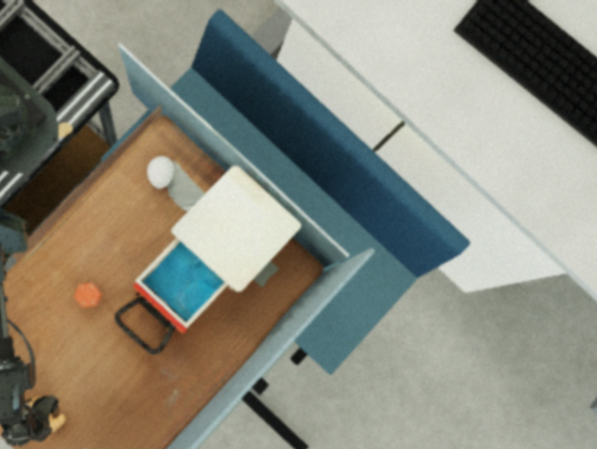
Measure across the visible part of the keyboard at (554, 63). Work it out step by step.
True span ≈ 13.2 cm
Endpoints: (531, 93), (574, 39)
Span in pixels = sqrt((574 - 531)^2 + (93 - 39)^2) = 69 px
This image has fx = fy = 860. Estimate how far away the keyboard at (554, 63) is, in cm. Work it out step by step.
Distance from the camera = focal length * true span / span in pixels = 860 * 13.2 / 69 = 164.5 cm
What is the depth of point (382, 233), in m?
1.718
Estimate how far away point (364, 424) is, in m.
2.197
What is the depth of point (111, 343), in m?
1.496
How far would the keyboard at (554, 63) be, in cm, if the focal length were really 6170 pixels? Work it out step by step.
Distance from the camera = focal length * true span / span in pixels = 6170 * 13.2 / 69 = 1180.3 cm
